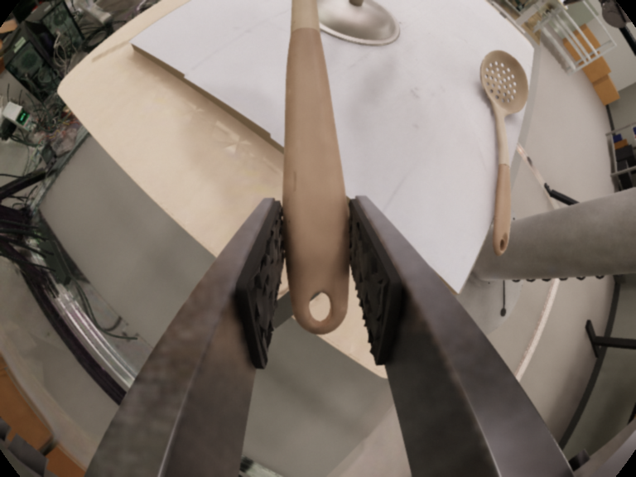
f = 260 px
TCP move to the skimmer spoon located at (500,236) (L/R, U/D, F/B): 8.4 inches right, then 2.6 inches down, then 5.5 inches forward.
